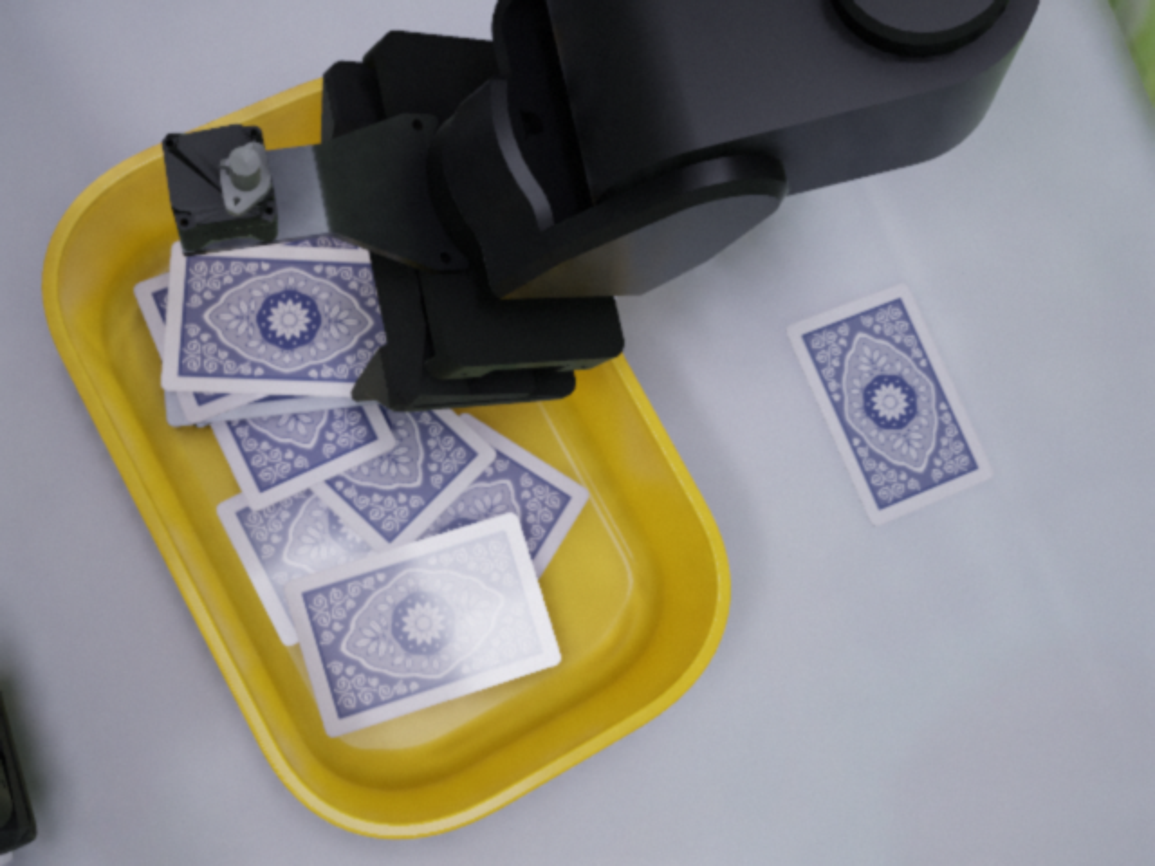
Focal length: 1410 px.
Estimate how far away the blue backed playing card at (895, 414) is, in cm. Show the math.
Actual span ≈ 8.7 cm
Endpoints: (846, 303), (934, 502)
Apparent span = √((934 - 846)² + (502 - 303)²) = 218 px
Distance = focal length × actual span / apparent span = 1410 × 8.7 / 218 = 56.3 cm
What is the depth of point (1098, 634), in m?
0.56
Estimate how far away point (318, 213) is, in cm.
37.6
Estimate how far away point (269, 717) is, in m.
0.45
